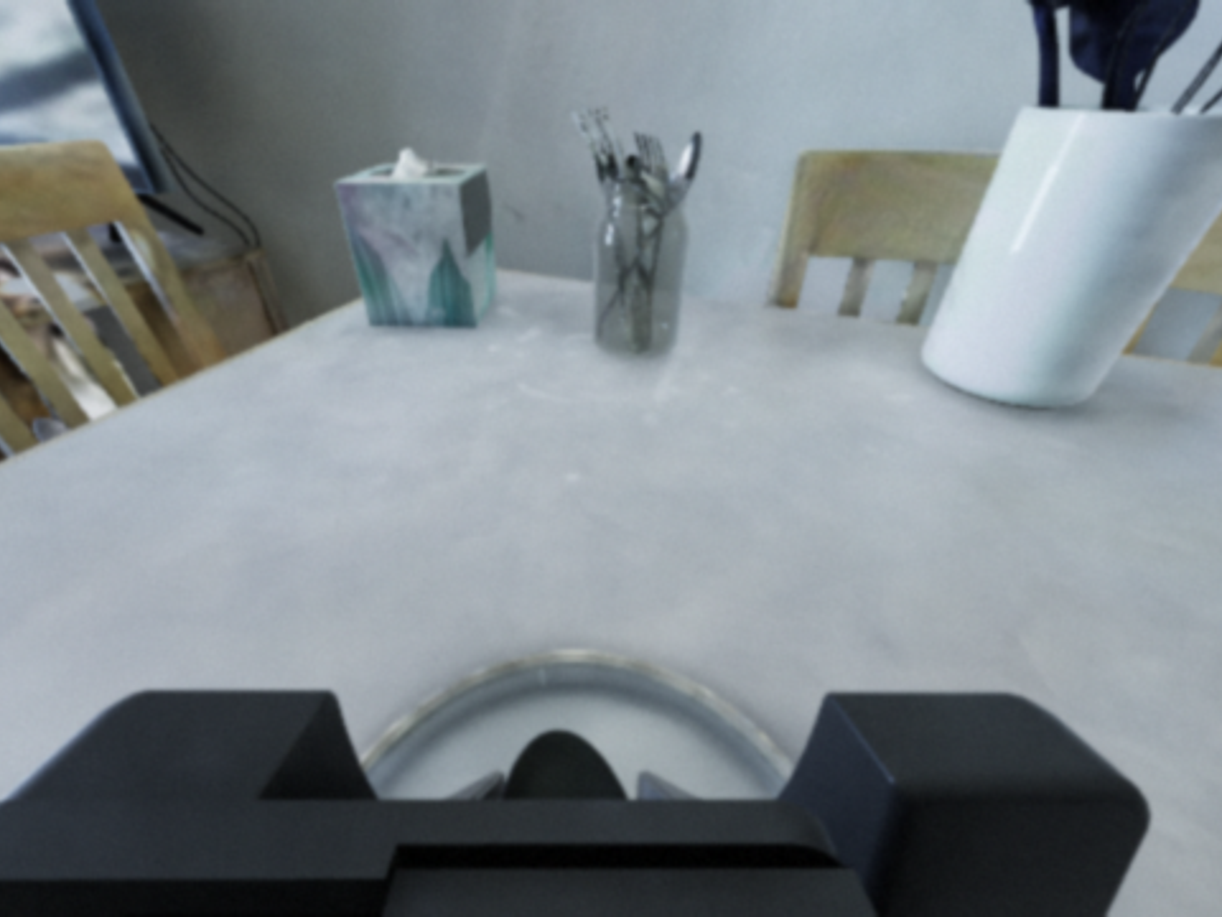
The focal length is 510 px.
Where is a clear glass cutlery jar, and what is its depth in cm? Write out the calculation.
Pixel: (622, 304)
Edge pixels: (631, 358), (648, 186)
Apparent size = √((648 − 631)² + (358 − 186)²) = 173 px
Actual size ≈ 13.2 cm
Distance = focal length × actual size / apparent size = 510 × 13.2 / 173 = 38.9 cm
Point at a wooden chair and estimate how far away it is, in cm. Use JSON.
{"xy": [87, 187], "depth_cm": 66.3}
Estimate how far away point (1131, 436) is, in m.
0.357
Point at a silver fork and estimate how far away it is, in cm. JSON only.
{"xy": [609, 166], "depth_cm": 40.5}
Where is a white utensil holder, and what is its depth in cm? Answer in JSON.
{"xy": [1106, 182], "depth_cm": 30.0}
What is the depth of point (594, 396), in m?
0.404
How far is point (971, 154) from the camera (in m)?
0.492
